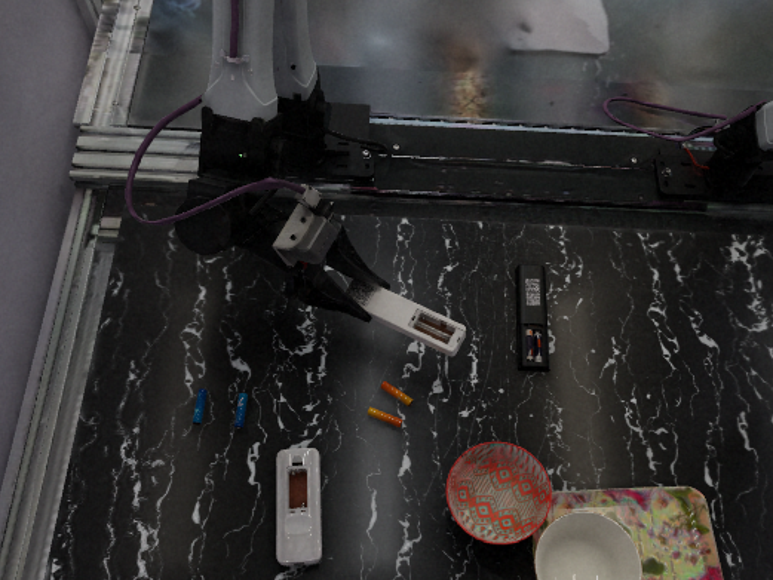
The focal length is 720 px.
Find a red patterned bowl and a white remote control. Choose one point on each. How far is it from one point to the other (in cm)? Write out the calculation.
Red patterned bowl: pixel (487, 473), depth ≈ 84.2 cm
White remote control: pixel (431, 322), depth ≈ 83.9 cm
Gap in the image plane ≈ 18.9 cm
Depth gap = 84.2 - 83.9 = 0.3 cm
Straight-line distance = √(gap in the image plane² + depth gap²) = √(18.9² + 0.3²) = 18.9 cm
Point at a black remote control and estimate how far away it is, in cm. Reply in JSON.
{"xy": [524, 276], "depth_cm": 95.4}
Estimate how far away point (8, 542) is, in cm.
81.7
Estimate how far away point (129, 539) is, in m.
0.798
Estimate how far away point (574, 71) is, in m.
1.124
